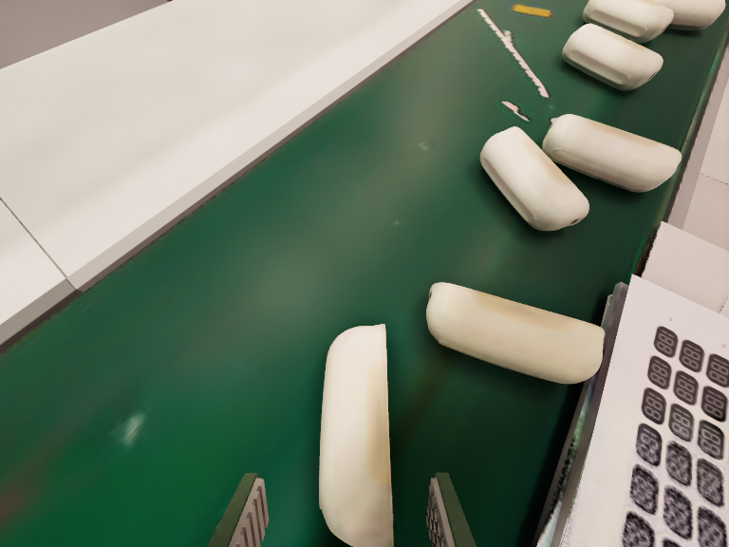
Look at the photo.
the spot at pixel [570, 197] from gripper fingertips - 25.1 centimeters
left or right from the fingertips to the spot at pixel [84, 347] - Left
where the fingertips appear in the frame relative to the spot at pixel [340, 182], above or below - Below
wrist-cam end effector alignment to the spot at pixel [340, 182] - Left by 1.8 centimeters, then up by 13.6 centimeters
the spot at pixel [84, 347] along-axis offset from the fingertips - 9.1 centimeters
